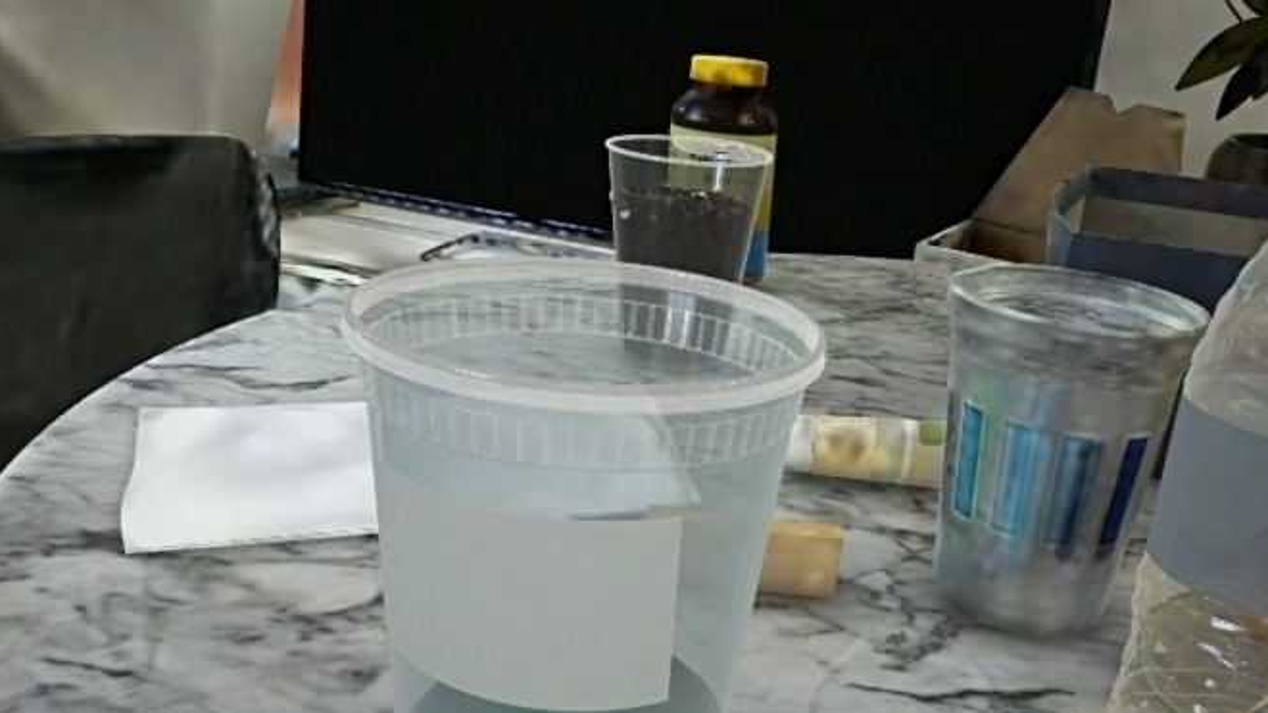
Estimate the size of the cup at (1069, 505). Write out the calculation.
Actual size ≈ 14.4 cm
Edges: (1064, 634), (1079, 271)
Size in pixels = √((1079 - 1064)² + (634 - 271)²) = 363 px
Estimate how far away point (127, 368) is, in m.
1.12
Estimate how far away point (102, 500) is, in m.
0.51
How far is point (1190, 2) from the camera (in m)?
1.48
